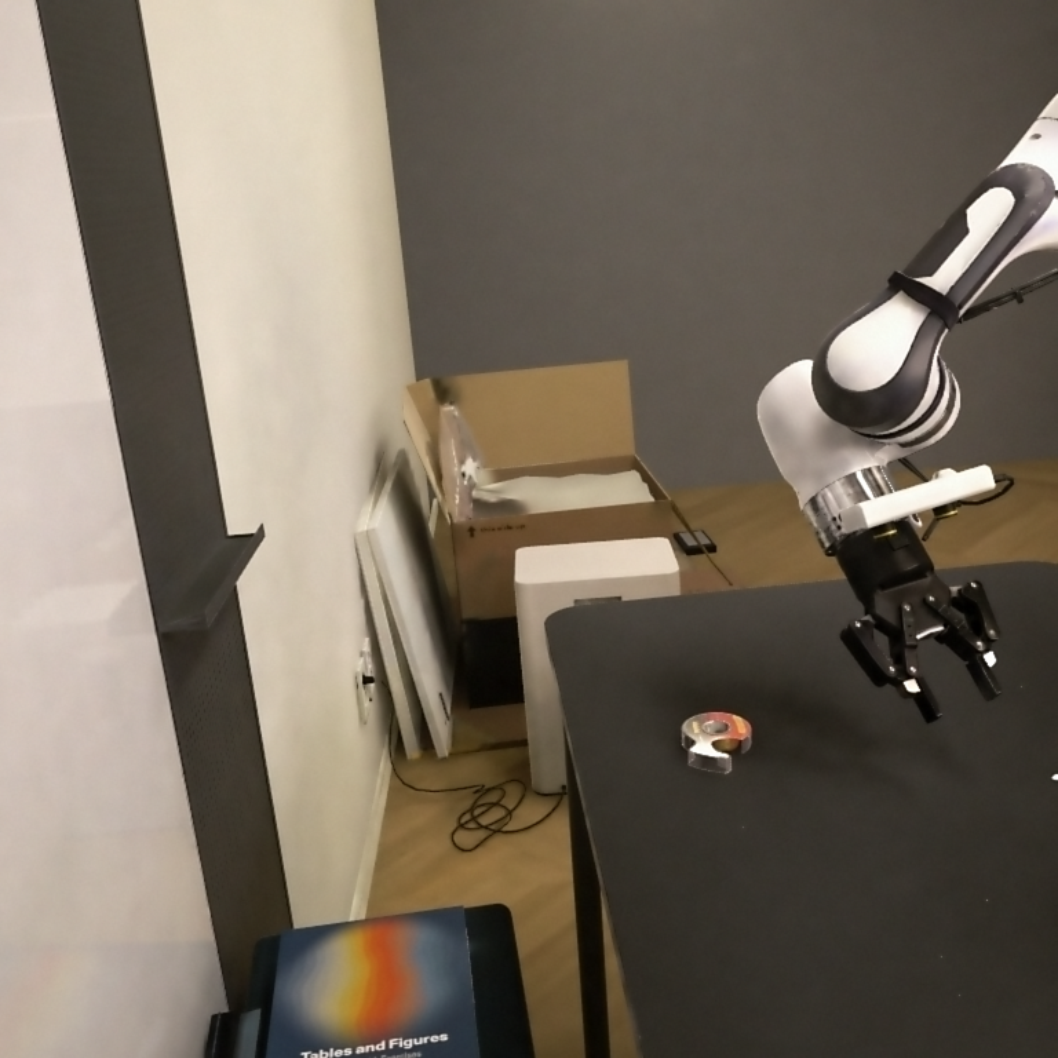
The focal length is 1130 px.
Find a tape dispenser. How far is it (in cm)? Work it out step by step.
Position in the image: (722, 736)
Endpoints: (682, 743), (751, 743)
Size in the image = 751 - 682 = 69 px
Actual size ~ 6.7 cm
Depth = focal length * actual size / size in the image = 1130 * 6.7 / 69 = 109.7 cm
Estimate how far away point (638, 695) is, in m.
1.22
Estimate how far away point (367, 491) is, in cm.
277.5
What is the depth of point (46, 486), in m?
0.89
